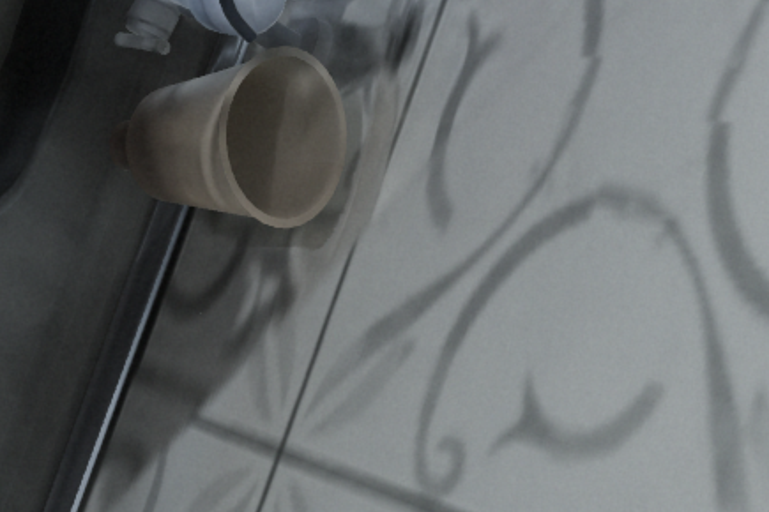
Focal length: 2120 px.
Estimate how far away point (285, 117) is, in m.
1.412
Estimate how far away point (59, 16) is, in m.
1.631
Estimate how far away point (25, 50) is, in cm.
165.1
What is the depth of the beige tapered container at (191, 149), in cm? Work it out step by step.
True span ~ 14.0 cm
Opposite edges: (141, 188), (344, 115)
Span in the image = sqrt((344 - 141)**2 + (188 - 115)**2) = 216 px
Distance = focal length * true span / span in the image = 2120 * 14.0 / 216 = 137.4 cm
